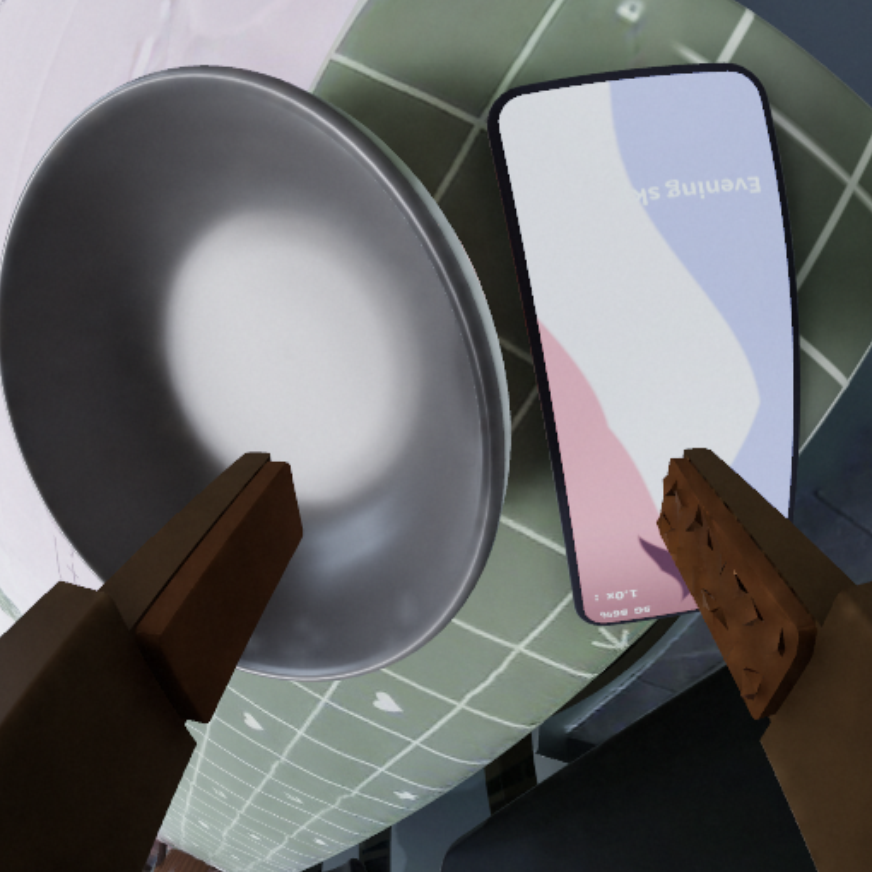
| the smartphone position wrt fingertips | right 5.4 centimetres / up 1.2 centimetres / forward 5.4 centimetres |
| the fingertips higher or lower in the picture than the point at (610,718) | higher |
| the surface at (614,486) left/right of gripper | right |
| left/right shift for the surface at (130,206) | left 8.3 centimetres |
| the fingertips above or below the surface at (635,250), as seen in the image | below |
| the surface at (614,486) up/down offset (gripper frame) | down 3.0 centimetres |
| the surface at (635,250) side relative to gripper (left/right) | right |
